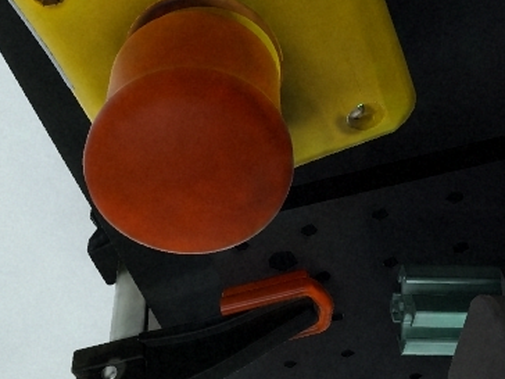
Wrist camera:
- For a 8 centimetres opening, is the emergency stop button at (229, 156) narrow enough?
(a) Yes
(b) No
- a
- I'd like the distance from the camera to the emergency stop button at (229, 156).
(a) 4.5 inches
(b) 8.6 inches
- a
